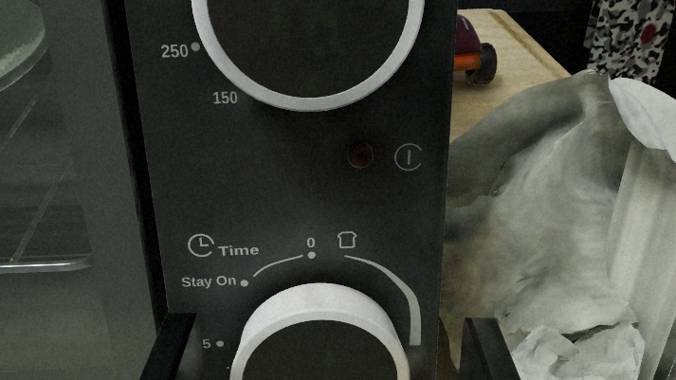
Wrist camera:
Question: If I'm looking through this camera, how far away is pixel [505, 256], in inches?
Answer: It's roughly 8.0 inches from the lens.

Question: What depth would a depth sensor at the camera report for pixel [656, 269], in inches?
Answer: Looks like 7.5 inches.

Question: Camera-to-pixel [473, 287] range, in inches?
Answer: 8.6 inches from the camera.

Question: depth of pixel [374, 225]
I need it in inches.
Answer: 6.4 inches or so.

